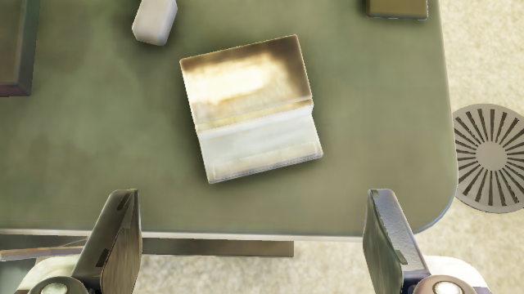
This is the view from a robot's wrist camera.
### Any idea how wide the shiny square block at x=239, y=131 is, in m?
0.043 m

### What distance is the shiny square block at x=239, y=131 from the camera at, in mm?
186 mm

